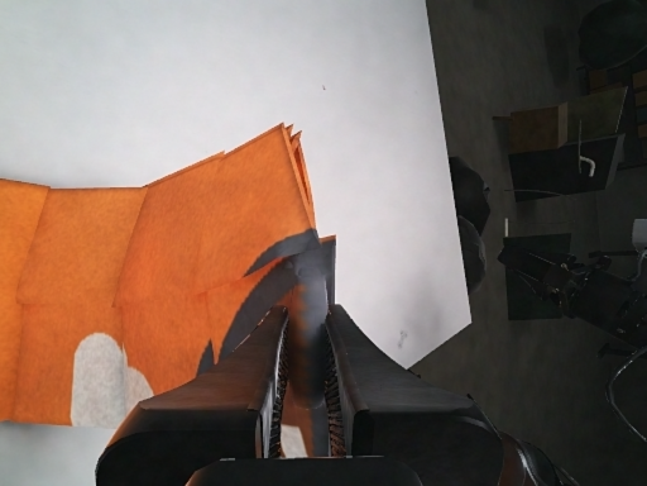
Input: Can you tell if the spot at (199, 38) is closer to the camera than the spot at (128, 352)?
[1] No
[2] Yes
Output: [1]
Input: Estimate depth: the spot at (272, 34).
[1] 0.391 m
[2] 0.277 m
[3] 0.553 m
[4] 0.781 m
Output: [1]
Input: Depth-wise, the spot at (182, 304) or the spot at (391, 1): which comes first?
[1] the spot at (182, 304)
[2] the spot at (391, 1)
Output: [1]
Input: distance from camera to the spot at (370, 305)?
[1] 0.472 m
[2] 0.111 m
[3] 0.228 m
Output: [1]
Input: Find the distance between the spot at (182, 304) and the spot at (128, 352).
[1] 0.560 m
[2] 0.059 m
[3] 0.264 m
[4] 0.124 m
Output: [2]
